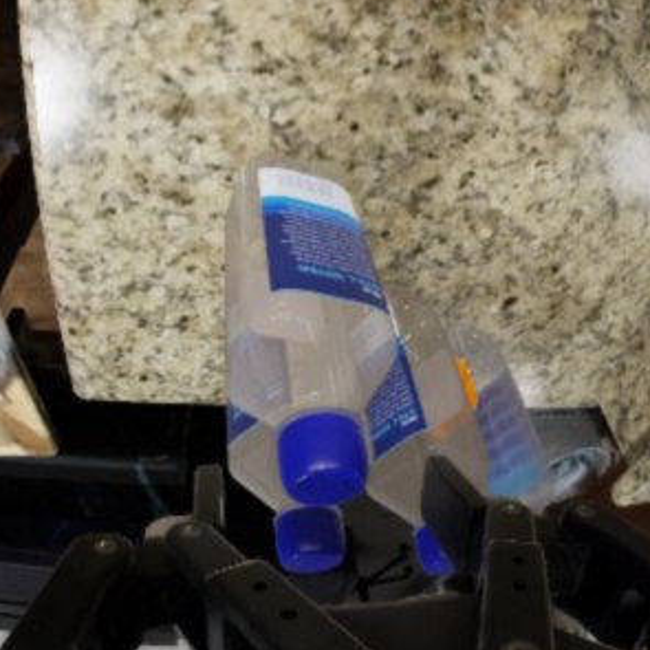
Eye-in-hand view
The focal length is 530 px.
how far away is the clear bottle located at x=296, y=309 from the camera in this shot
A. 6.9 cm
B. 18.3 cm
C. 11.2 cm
B.
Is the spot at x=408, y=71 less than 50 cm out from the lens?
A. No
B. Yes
B.
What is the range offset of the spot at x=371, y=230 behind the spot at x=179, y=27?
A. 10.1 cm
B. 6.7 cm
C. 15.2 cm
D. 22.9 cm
A.
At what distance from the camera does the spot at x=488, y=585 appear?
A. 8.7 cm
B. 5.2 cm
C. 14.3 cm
A.
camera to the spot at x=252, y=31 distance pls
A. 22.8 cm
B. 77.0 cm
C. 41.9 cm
A.
